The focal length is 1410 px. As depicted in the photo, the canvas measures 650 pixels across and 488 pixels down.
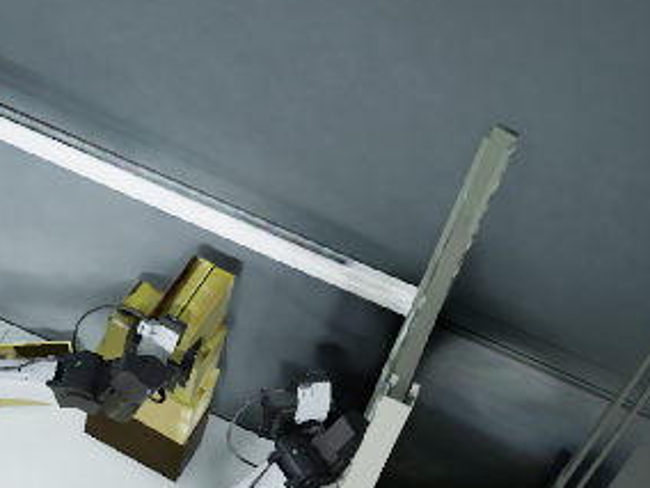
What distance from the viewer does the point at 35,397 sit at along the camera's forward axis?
2.192 metres

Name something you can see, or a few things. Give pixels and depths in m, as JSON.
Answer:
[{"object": "cardboard box", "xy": [172, 415], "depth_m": 2.517}]

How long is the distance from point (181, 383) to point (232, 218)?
28.1 cm

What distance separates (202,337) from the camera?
2.333 metres

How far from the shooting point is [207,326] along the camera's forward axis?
2.338 m

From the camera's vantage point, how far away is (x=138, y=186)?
235.3 centimetres

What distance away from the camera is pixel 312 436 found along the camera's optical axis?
7.548 ft

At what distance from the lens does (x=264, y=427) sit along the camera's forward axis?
2348 millimetres

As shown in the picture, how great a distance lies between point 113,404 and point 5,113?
21.33 inches

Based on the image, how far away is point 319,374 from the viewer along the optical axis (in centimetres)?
231.5

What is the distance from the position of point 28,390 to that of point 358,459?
634 mm

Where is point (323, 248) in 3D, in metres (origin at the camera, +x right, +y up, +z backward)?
(-0.002, -0.007, -2.328)

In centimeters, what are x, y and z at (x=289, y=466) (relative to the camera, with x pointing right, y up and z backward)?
(-5.6, -34.3, -220.2)

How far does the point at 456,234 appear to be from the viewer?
83.59 inches

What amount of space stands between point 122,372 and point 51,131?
0.472 meters
